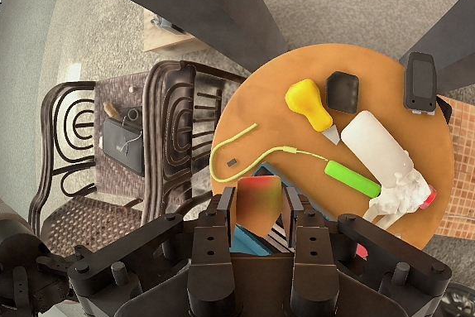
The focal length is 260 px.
Wider than 1 cm? I mean the pentagonal block.
1. Yes
2. No
Answer: 1
How far from the pentagonal block located at (264, 195) is the wicker chair located at (160, 184)?
1. 6.7 cm
2. 13.0 cm
3. 25.0 cm
4. 48.1 cm
Answer: 4
How far from the camera would you say the pentagonal block is?
1. 11.0 cm
2. 15.4 cm
Answer: 2
Between the dark grey gadget and the wicker chair located at (160, 184), which is nearer the lens?
1. the wicker chair
2. the dark grey gadget
Answer: 2
